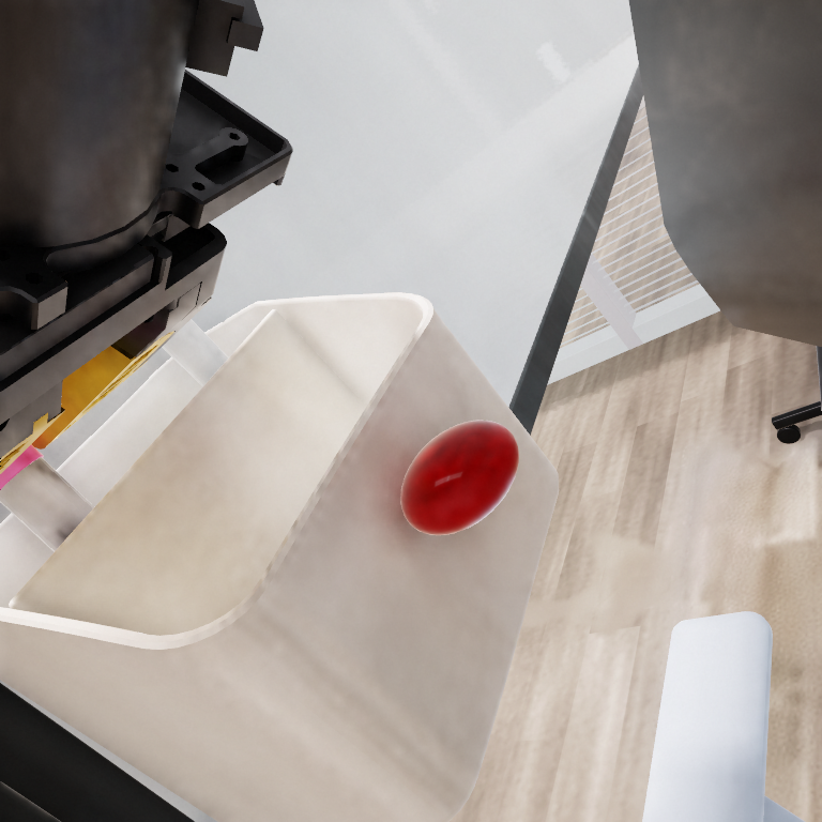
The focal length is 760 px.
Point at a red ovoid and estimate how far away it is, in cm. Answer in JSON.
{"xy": [466, 496], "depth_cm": 15.6}
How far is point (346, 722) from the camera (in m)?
0.15
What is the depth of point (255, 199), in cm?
33.1
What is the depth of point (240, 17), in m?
0.12
